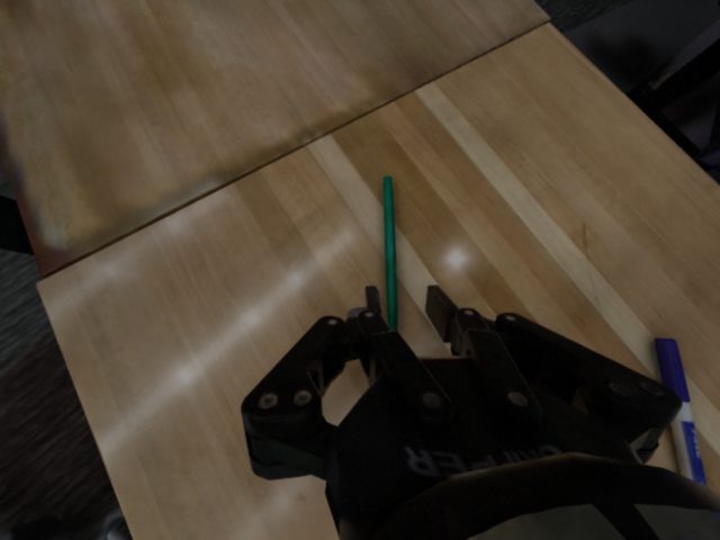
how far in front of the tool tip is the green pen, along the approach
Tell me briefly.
It's 6.7 cm.

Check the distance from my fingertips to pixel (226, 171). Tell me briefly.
Something like 19.9 cm.

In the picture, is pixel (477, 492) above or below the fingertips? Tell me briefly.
Pixel (477, 492) appears below the fingertips in the picture.

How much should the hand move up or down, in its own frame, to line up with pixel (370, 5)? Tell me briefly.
Go 27.5 cm up.

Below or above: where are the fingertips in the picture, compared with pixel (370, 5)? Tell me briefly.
The fingertips appear below pixel (370, 5) in the picture.

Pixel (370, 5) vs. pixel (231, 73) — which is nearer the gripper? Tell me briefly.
The answer is pixel (231, 73).

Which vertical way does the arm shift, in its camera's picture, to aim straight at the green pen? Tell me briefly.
Looks like up.

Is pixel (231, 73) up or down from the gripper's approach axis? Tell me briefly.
It's up.

